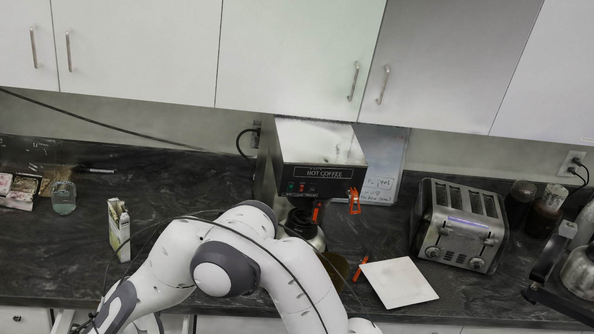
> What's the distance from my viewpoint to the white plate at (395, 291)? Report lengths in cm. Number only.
157
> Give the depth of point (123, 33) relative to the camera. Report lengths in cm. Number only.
128
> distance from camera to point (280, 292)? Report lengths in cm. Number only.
89
